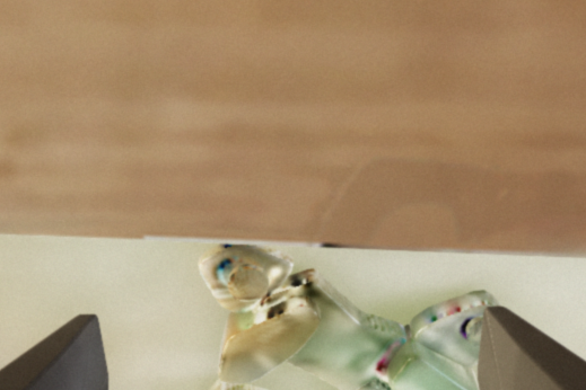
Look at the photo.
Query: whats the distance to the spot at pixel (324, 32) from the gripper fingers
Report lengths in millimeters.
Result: about 48 millimeters
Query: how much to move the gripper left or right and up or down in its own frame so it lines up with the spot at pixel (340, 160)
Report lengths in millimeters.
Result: right 7 millimeters, then up 29 millimeters
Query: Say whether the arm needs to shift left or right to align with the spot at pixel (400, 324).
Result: right
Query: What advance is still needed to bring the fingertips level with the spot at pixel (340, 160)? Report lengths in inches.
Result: about 0.2 inches
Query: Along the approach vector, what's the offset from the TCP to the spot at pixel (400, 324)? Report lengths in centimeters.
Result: about 1.0 centimeters
